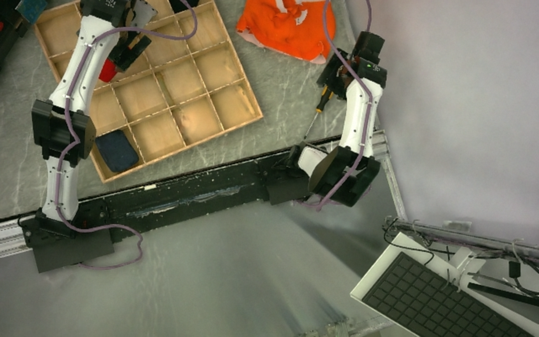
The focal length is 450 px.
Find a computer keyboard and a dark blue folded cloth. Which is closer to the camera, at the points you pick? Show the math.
Computer keyboard: at (414, 308), depth ≈ 97.7 cm
Dark blue folded cloth: at (122, 156), depth ≈ 113.7 cm
Comparison: 97.7 < 113.7
Answer: computer keyboard
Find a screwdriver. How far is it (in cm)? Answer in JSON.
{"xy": [324, 98], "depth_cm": 128.2}
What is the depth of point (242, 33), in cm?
126.0
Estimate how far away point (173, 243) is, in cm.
119.8
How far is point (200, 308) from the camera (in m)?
1.212
